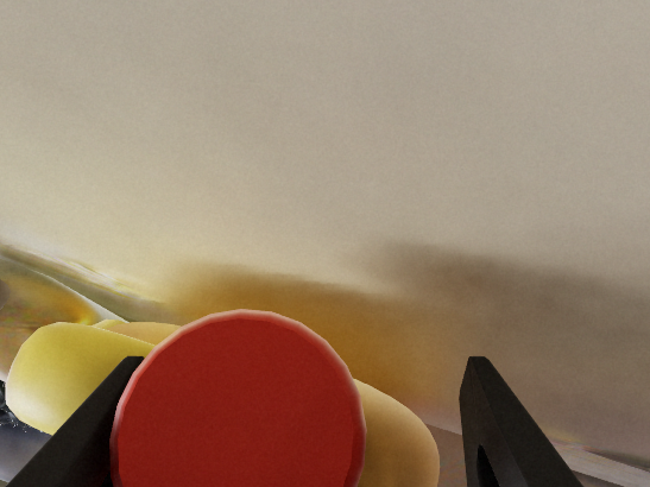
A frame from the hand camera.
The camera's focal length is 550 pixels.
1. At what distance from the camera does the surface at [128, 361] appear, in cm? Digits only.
10.0
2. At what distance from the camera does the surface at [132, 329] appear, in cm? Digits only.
22.0
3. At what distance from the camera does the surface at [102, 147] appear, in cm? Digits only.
8.8
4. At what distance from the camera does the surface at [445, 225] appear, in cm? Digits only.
7.5
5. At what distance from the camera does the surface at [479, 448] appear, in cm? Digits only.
9.6
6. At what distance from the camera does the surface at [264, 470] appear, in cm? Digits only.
7.9
